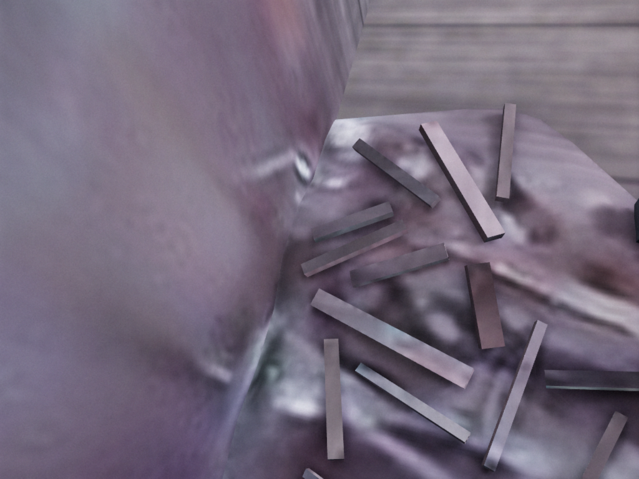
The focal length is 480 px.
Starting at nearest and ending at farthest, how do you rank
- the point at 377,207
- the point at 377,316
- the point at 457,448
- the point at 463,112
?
the point at 457,448 < the point at 377,316 < the point at 377,207 < the point at 463,112

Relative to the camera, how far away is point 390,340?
0.422 meters

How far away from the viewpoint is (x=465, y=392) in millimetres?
397

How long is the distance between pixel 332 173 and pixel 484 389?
0.270 m

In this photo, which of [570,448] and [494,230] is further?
[494,230]

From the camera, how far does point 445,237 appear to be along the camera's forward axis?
0.449 metres

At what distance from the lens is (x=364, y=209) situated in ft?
1.580

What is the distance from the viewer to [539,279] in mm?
424

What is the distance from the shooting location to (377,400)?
16.45 inches

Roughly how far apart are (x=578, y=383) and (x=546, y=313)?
6.3 cm

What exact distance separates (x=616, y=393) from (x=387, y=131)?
0.325 metres

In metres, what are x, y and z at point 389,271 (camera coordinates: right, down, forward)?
(0.065, 0.030, 0.447)

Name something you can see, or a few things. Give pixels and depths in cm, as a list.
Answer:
- wood slat [332,404]: 41.0 cm

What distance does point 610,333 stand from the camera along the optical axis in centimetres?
40.4

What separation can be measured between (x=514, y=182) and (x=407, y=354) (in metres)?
0.211

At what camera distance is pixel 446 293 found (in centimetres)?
42.3

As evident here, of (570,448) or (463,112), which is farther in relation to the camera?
(463,112)

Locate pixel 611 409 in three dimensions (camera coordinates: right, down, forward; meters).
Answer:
(0.228, 0.133, 0.377)
